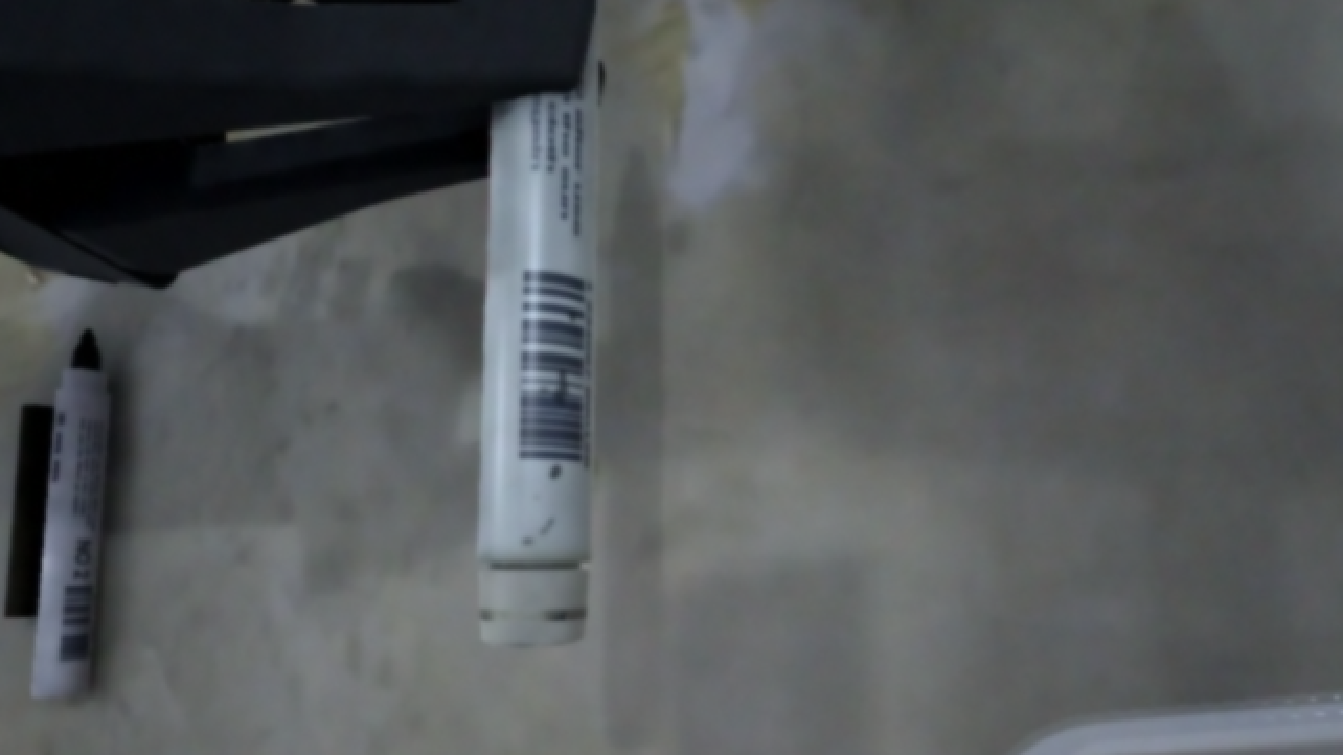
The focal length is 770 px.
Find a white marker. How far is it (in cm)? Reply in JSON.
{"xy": [63, 576], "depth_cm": 24.9}
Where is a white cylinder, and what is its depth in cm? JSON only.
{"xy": [511, 605], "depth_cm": 9.3}
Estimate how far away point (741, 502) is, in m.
0.184
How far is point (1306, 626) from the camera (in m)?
0.143
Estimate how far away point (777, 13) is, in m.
0.193
